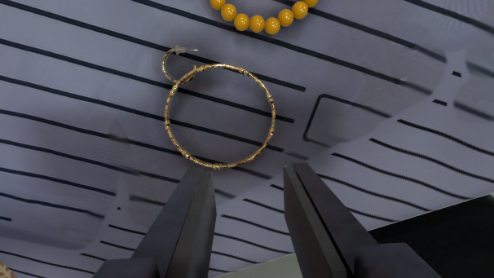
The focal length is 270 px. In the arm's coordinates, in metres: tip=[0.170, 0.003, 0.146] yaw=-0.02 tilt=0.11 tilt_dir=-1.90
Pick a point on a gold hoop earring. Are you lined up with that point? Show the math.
Gold hoop earring: at (168, 76)
Spot straight below the gripper: (247, 112)
Offset right in the picture ≈ -0.040 m
Offset up in the picture ≈ 0.023 m
Picture right, in the arm's axes = (cos(yaw), sin(yaw)) = (cos(-0.02), sin(-0.02)) = (1.000, -0.020)
Picture up, in the arm's axes = (-sin(yaw), cos(yaw)) = (0.020, 1.000)
Move = offset right * picture right + offset up * picture up = -0.040 * (1.000, -0.020) + 0.023 * (0.020, 1.000) = (-0.040, 0.024) m
Target = tip + move = (0.170, 0.003) + (-0.040, 0.024) = (0.130, 0.027) m
Length of the move = sqrt((-0.040)^2 + 0.024^2) = 0.047 m
Lined up (within 0.02 m)? 0.047 >= 0.02, so no
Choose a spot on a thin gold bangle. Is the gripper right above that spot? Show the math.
Thin gold bangle: at (173, 91)
Spot straight below the gripper: (247, 112)
Offset right in the picture ≈ -0.038 m
Offset up in the picture ≈ 0.016 m
Picture right, in the arm's axes = (cos(yaw), sin(yaw)) = (cos(-0.02), sin(-0.02)) = (1.000, -0.020)
Picture up, in the arm's axes = (-sin(yaw), cos(yaw)) = (0.020, 1.000)
Move = offset right * picture right + offset up * picture up = -0.038 * (1.000, -0.020) + 0.016 * (0.020, 1.000) = (-0.038, 0.017) m
Target = tip + move = (0.170, 0.003) + (-0.038, 0.017) = (0.132, 0.020) m
Length of the move = sqrt((-0.038)^2 + 0.017^2) = 0.042 m
Lined up (within 0.02 m)? 0.042 >= 0.02, so no
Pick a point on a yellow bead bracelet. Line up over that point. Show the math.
Yellow bead bracelet: at (286, 15)
Spot straight below the gripper: (247, 112)
Offset right in the picture ≈ 0.020 m
Offset up in the picture ≈ 0.049 m
Picture right, in the arm's axes = (cos(yaw), sin(yaw)) = (cos(-0.02), sin(-0.02)) = (1.000, -0.020)
Picture up, in the arm's axes = (-sin(yaw), cos(yaw)) = (0.020, 1.000)
Move = offset right * picture right + offset up * picture up = 0.020 * (1.000, -0.020) + 0.049 * (0.020, 1.000) = (0.021, 0.049) m
Target = tip + move = (0.170, 0.003) + (0.021, 0.049) = (0.191, 0.052) m
Length of the move = sqrt(0.021^2 + 0.049^2) = 0.053 m
Already lined up (within 0.02 m)? 0.053 >= 0.02, so no
